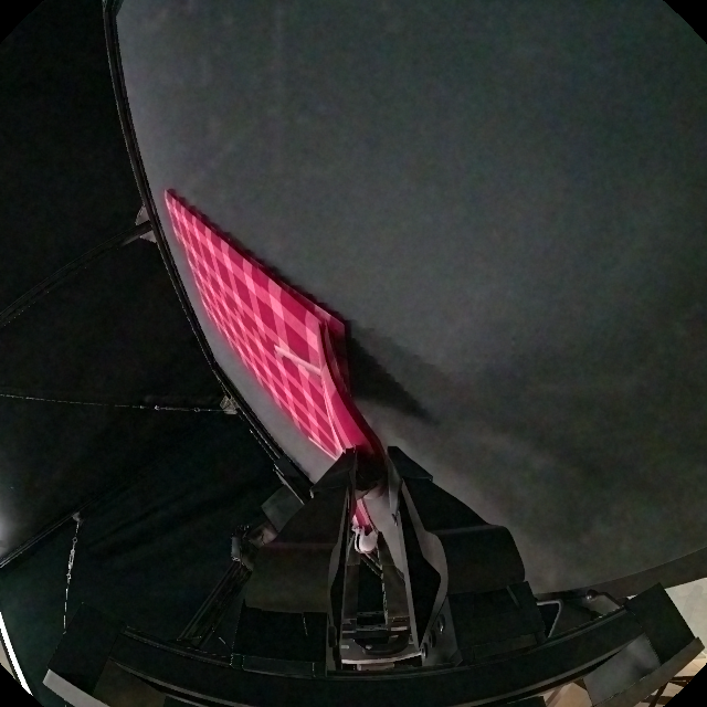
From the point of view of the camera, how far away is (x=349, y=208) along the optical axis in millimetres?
117

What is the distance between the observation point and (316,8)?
0.212 feet

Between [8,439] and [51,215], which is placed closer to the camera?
[51,215]

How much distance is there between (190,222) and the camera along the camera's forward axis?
0.280m

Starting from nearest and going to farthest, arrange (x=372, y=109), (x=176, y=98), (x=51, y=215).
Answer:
1. (x=372, y=109)
2. (x=176, y=98)
3. (x=51, y=215)

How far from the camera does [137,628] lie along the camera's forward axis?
1.594 ft

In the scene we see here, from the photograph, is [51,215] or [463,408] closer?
[463,408]

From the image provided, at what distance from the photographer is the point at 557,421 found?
0.300 feet

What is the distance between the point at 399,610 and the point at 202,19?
435 mm

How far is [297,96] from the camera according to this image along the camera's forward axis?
9.9 centimetres

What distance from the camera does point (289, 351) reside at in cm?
23.1

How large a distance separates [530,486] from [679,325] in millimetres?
95

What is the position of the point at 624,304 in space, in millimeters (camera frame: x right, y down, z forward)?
(65, -12, 58)

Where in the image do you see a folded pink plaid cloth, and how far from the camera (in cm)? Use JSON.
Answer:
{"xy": [319, 394], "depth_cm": 23.5}

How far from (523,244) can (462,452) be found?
10.5 cm

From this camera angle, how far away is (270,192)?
6.07 inches

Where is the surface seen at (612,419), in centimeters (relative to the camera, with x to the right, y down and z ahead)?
(7.7, 1.9, 7.3)

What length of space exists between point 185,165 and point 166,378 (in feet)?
2.070
